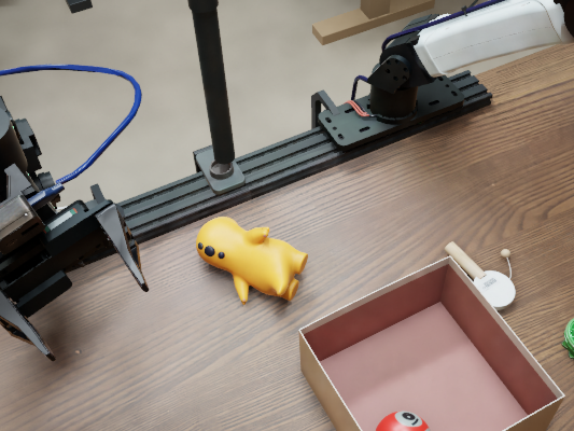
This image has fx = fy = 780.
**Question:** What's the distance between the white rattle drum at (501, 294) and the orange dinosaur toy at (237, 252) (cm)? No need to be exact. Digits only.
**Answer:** 31

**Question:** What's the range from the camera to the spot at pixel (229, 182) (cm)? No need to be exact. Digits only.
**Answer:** 101

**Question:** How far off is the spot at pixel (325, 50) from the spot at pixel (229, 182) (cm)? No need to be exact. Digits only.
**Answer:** 144

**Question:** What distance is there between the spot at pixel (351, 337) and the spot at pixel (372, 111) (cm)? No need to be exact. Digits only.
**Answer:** 34

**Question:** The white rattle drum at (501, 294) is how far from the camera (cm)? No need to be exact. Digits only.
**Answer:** 91

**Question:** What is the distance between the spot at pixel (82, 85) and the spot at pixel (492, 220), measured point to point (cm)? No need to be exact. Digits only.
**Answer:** 161

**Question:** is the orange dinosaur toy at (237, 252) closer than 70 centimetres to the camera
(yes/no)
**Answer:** No.

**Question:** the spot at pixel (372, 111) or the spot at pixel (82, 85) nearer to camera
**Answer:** spot at pixel (372, 111)

